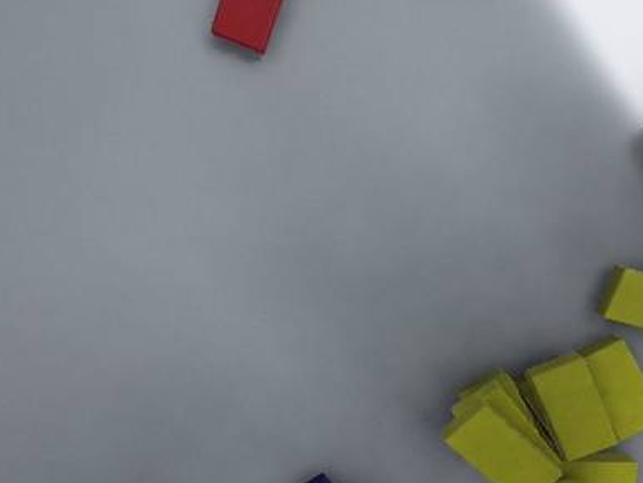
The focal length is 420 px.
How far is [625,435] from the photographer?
0.189m

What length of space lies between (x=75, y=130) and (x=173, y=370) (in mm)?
114

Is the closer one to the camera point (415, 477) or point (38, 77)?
point (38, 77)

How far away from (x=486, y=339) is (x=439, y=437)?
0.051 metres

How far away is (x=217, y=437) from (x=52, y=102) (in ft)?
0.545

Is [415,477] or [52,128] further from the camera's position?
[415,477]

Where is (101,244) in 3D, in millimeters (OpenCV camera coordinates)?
(-98, 2, 174)

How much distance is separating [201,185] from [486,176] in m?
0.116

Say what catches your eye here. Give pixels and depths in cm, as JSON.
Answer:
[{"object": "yellow domino brick", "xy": [565, 404], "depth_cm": 17.8}]

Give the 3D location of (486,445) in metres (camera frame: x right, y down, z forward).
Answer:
(0.061, 0.078, 0.164)

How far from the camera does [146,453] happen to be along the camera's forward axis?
194 millimetres

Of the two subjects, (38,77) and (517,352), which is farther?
(517,352)

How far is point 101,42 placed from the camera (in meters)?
0.159

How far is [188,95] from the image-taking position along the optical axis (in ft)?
0.539

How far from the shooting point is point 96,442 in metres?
0.192

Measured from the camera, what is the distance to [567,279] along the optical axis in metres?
0.184

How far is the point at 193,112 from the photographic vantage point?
6.52 inches

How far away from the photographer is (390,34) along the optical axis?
16.3 cm
